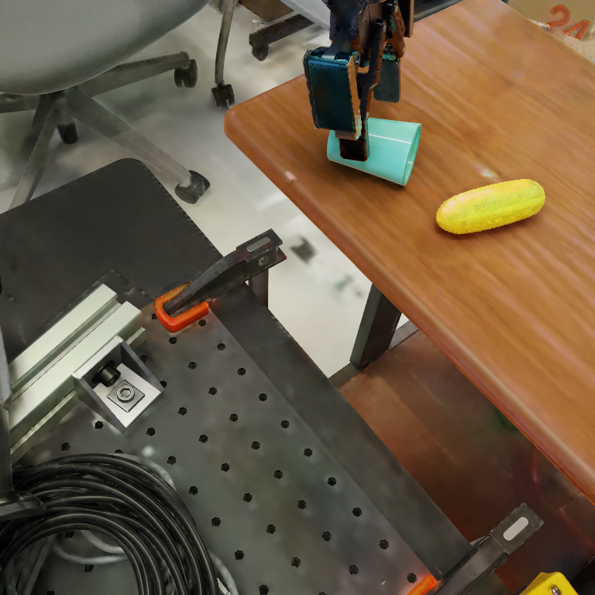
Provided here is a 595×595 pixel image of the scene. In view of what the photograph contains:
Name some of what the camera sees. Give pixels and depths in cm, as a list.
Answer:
- coiled black cable (130,512): 40.0 cm
- yellow corn (467,214): 49.6 cm
- clamp (210,285): 49.4 cm

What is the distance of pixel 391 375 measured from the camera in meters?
1.232

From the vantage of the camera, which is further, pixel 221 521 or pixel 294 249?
pixel 294 249

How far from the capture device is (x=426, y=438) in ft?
3.830

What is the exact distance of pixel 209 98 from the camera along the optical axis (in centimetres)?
171.0

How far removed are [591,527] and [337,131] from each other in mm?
922

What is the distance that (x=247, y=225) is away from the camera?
1488mm

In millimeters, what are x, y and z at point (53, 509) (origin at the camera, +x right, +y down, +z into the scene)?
(-142, 123, 385)

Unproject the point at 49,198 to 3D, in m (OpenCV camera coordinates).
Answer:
(-0.212, -0.085, 0.570)

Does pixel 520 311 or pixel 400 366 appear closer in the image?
pixel 520 311

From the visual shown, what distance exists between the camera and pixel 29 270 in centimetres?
52.9

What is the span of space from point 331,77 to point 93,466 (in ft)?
0.915

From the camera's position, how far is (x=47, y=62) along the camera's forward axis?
3.222ft

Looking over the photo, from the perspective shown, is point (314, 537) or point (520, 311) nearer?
point (314, 537)

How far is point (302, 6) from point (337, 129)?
81.0cm

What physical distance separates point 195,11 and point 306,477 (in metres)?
0.933

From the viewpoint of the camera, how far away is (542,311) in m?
0.486

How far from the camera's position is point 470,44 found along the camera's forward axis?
0.656 meters
